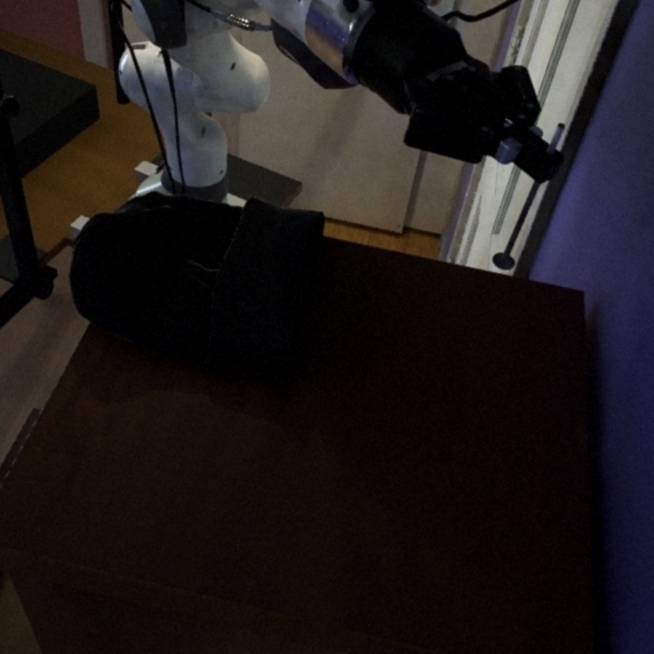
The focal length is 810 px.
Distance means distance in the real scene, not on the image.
Straight-line distance, the spot at x=407, y=545 to the spot at x=599, y=234: 39.8 cm.
The estimated depth of the spot at x=200, y=140 from the camera is 145.4 cm.
A straight line from the spot at x=17, y=448 to the spot at x=314, y=36 would be 66.1 cm long.
